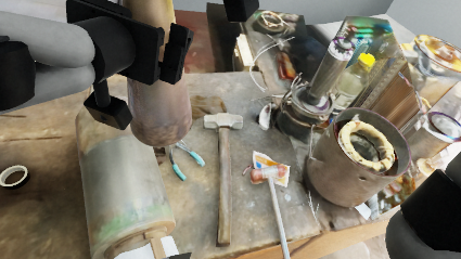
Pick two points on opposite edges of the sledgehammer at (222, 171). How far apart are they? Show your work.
Actual span ≈ 31.5 cm
Edges: (222, 112), (222, 246)
Apparent span = 246 − 112 = 134 px
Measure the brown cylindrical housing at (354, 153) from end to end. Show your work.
Actual span ≈ 26.2 cm
Edges: (336, 116), (385, 213)
Apparent span = √((385 − 336)² + (213 − 116)²) = 109 px
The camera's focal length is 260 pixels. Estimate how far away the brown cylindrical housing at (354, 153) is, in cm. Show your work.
Distance from the camera = focal length × actual span / apparent span = 260 × 26.2 / 109 = 62.5 cm
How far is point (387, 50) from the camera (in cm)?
68.0
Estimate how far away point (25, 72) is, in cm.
19.7
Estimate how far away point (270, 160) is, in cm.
66.7
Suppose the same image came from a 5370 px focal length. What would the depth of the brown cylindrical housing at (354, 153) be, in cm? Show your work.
Distance from the camera = focal length × actual span / apparent span = 5370 × 26.2 / 109 = 1290.8 cm
